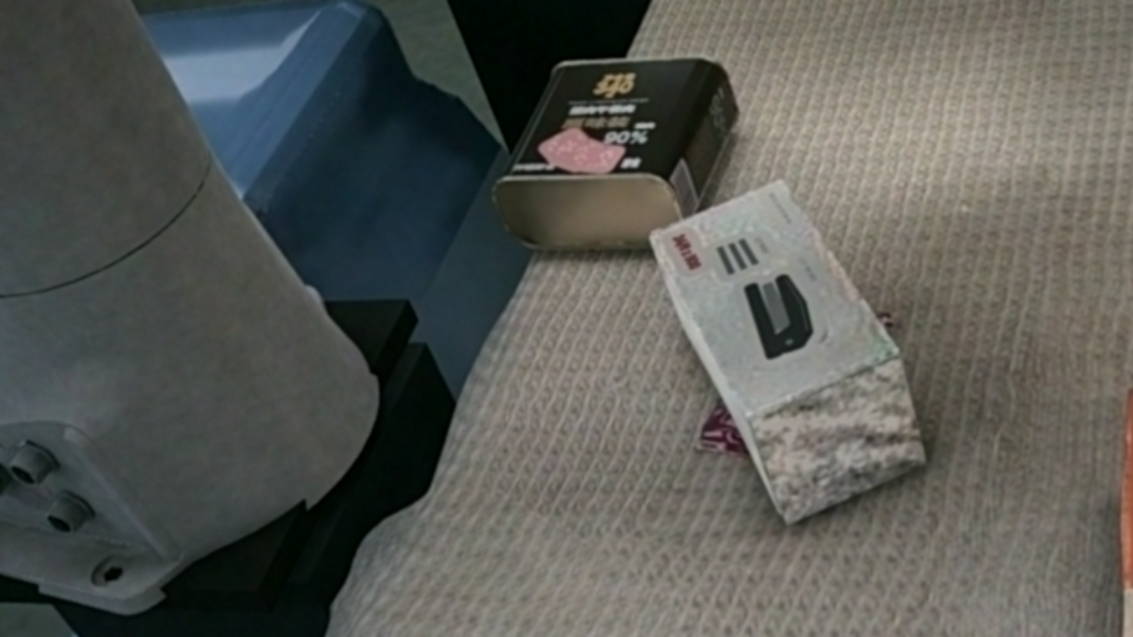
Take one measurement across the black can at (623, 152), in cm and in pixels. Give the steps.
True size ≈ 10.1 cm
Opposite edges: (511, 156), (721, 150)
Apparent size = √((721 − 511)² + (156 − 150)²) = 210 px
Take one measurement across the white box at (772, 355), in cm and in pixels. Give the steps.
True size ≈ 7.0 cm
Opposite edges: (716, 385), (869, 306)
Apparent size = √((869 − 716)² + (385 − 306)²) = 172 px
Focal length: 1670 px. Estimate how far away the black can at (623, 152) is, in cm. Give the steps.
Depth = focal length × true size ÷ apparent size = 1670 × 10.1 ÷ 210 = 80.3 cm
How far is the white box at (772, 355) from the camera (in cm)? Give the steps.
Depth = focal length × true size ÷ apparent size = 1670 × 7.0 ÷ 172 = 68.0 cm
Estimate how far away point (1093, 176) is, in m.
0.760
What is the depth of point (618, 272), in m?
0.784
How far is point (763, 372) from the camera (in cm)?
62.4
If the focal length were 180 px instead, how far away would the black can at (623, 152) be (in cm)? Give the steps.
Depth = focal length × true size ÷ apparent size = 180 × 10.1 ÷ 210 = 8.7 cm
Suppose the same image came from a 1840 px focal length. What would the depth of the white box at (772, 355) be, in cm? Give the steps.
Depth = focal length × true size ÷ apparent size = 1840 × 7.0 ÷ 172 = 74.9 cm
